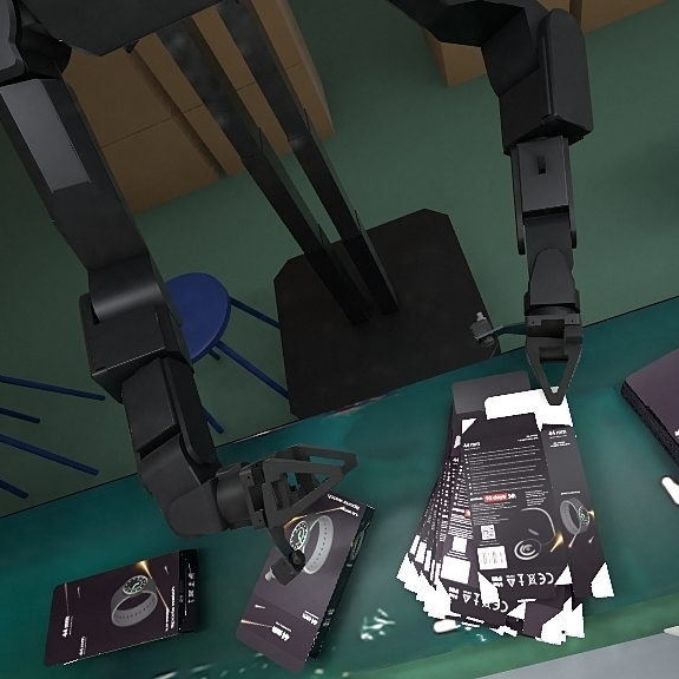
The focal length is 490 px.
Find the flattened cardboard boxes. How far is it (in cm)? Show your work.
Location: (547, 532)
Endpoints: (515, 371), (547, 598)
Apparent size = sqrt((547 - 515)^2 + (598 - 371)^2) = 229 px
Physical size ≈ 26.1 cm
Distance = focal length * physical size / apparent size = 490 * 26.1 / 229 = 55.8 cm
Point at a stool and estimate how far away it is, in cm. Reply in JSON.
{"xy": [199, 294], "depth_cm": 136.7}
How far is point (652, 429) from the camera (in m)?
0.612
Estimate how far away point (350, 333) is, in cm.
142.6
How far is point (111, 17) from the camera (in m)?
0.557
